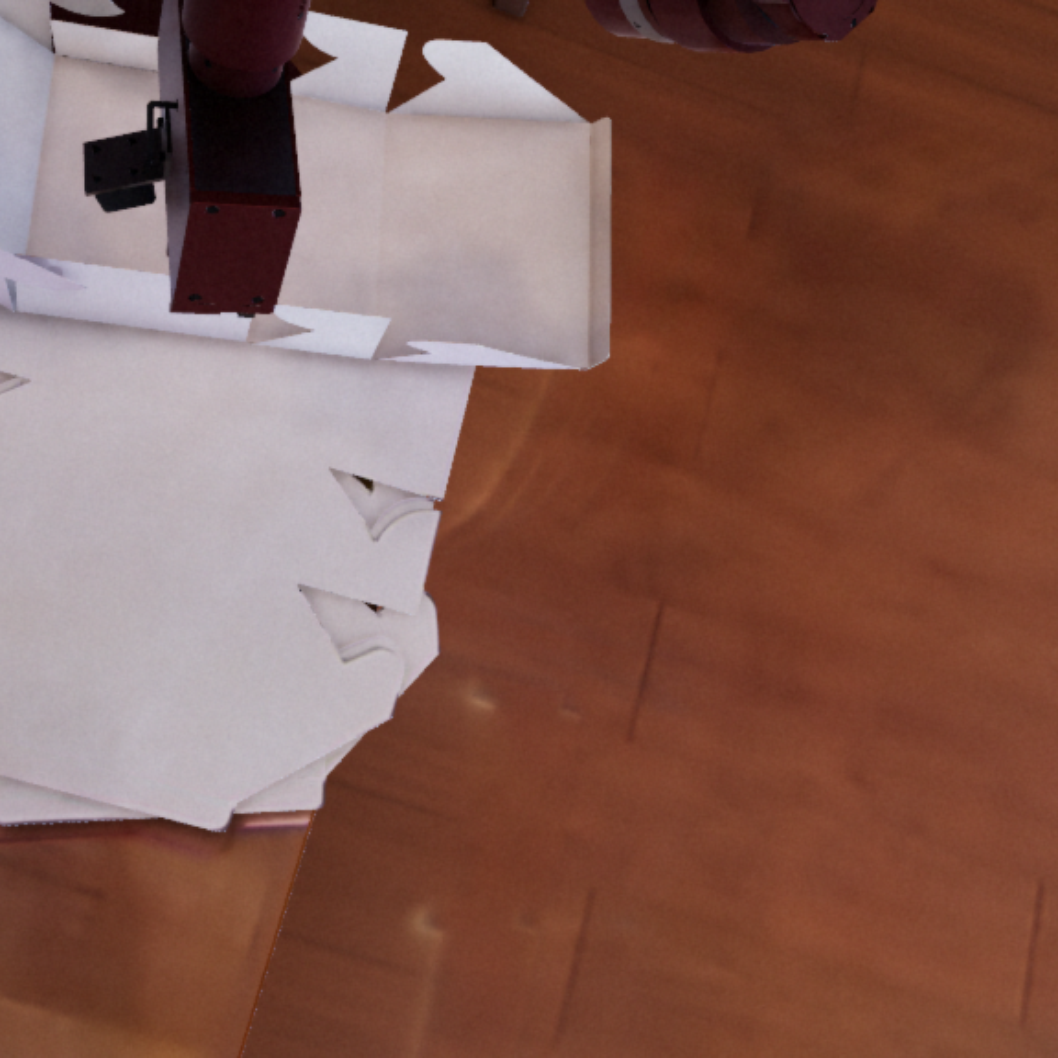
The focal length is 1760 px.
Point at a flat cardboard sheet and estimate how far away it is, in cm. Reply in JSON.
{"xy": [204, 506], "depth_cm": 90.5}
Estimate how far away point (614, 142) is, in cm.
197.3
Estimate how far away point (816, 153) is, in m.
2.033
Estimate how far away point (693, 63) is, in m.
2.036
